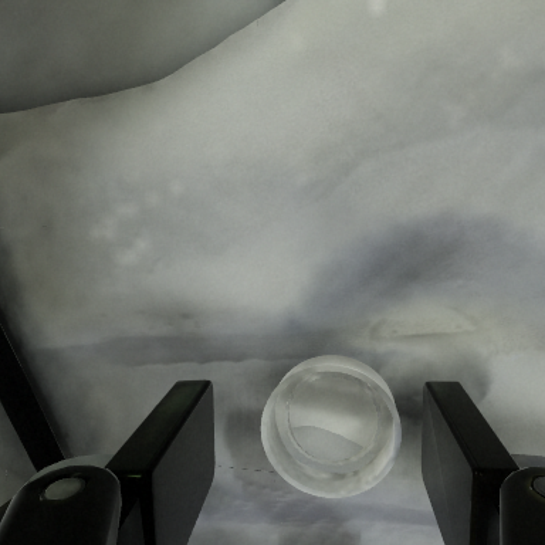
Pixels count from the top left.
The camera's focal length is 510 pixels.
The range from the camera to the clear round lid seen at (372, 409) is 11.6 cm.
Measured across, the clear round lid seen at (372, 409) comes to 3.0 cm.
